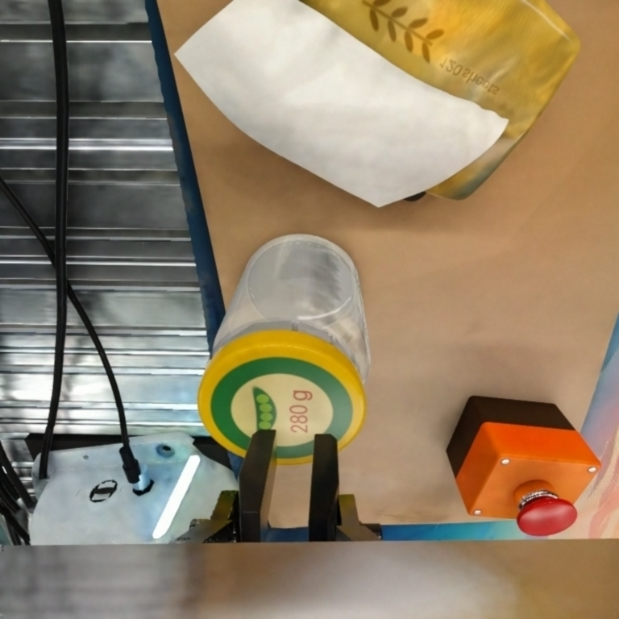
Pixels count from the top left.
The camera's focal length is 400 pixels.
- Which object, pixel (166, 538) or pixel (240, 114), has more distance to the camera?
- That would be pixel (166, 538).
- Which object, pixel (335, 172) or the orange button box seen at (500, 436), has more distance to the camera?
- That would be the orange button box seen at (500, 436).
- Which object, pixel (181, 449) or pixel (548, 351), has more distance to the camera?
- That would be pixel (181, 449).
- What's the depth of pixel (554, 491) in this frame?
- 11.2 inches from the camera.
